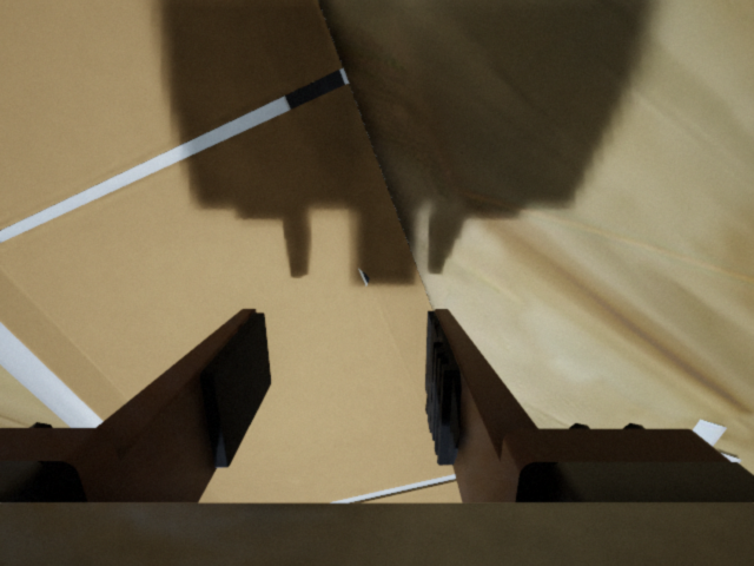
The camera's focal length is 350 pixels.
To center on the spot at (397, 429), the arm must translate right.
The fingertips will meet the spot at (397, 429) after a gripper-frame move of 0.02 m right, 0.08 m down and 0.06 m forward.
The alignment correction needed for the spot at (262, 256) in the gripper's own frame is 0.04 m left and 0.02 m up.
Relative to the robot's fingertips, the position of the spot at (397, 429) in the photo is lower.
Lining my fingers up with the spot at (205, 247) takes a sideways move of 0.06 m left.
